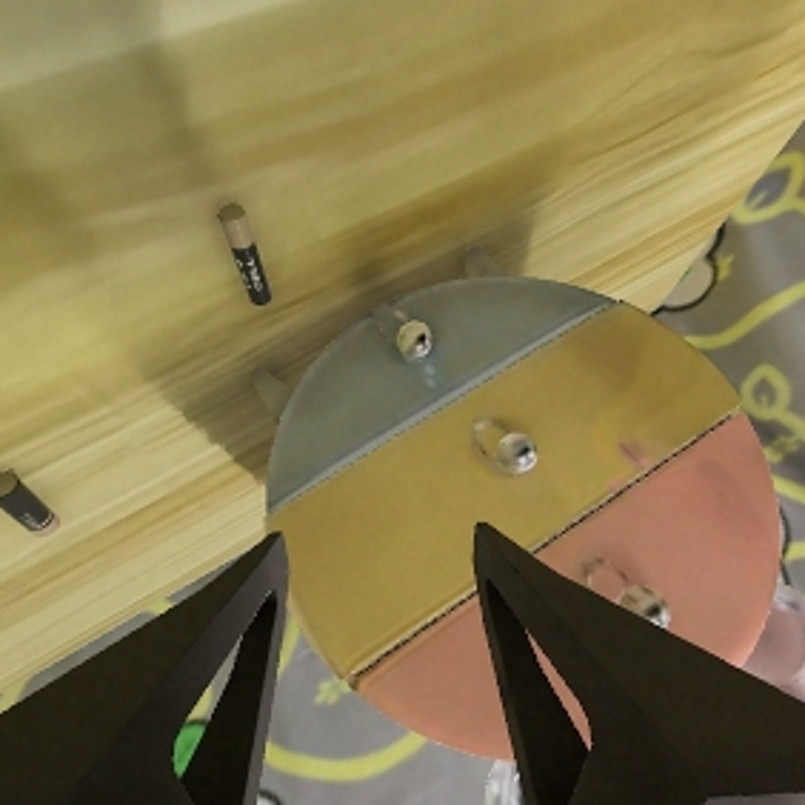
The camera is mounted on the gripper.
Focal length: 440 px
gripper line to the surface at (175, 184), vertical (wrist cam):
up 0.086 m
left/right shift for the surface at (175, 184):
left 0.069 m
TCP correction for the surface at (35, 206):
left 0.105 m; up 0.079 m
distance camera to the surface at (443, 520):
0.195 m
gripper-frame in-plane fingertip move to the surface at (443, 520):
right 0.029 m; down 0.043 m
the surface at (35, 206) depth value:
0.135 m
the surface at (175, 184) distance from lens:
0.151 m
